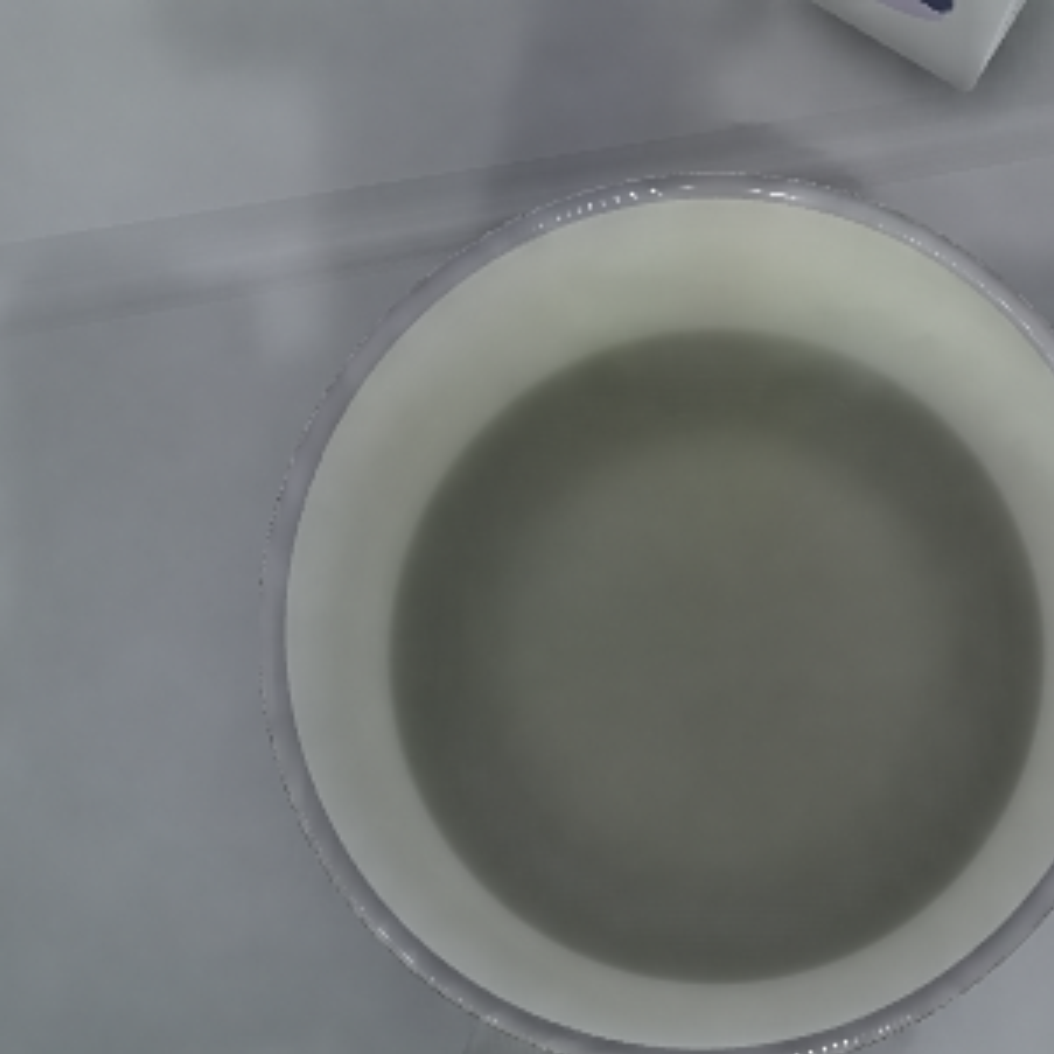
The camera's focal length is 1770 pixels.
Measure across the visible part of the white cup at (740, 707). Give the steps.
True size: about 8.2 cm
Opposite edges: (540, 207), (874, 1043)
Size in pixels = sqrt((874 - 540)^2 + (1043 - 207)^2) = 900 px
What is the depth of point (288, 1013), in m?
0.243
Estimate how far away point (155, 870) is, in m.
0.245
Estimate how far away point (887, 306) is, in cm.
19.6
